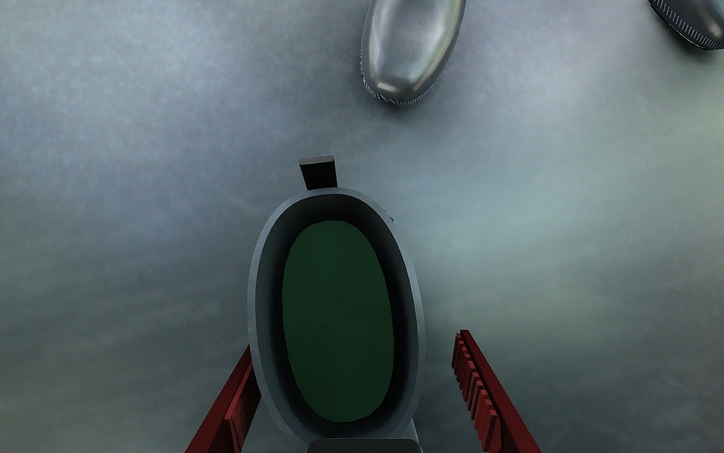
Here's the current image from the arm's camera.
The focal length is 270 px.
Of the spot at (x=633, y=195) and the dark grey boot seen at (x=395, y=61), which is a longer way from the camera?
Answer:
The spot at (x=633, y=195).
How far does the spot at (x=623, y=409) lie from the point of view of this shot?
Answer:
About 23.5 centimeters.
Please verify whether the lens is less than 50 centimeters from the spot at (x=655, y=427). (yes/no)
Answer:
Yes.
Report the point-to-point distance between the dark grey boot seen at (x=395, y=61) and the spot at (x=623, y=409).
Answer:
About 34.9 centimeters.
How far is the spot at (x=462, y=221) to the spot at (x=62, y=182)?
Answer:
About 34.2 centimeters.
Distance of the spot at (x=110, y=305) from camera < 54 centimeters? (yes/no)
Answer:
Yes.
